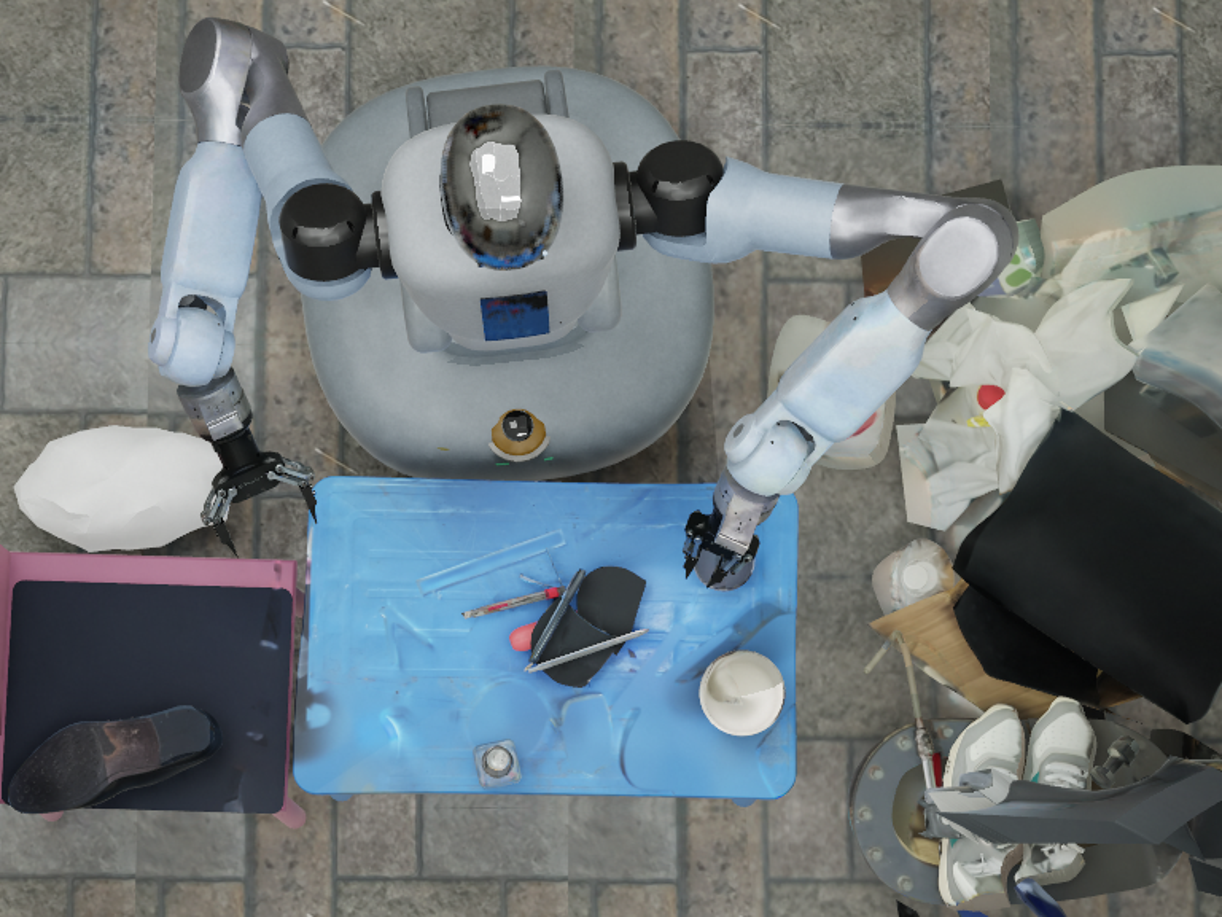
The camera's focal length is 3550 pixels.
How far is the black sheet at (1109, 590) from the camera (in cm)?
486.5
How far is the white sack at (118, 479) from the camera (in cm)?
498.1
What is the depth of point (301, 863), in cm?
497.6
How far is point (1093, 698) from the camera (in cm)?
471.6
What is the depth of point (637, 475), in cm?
506.7
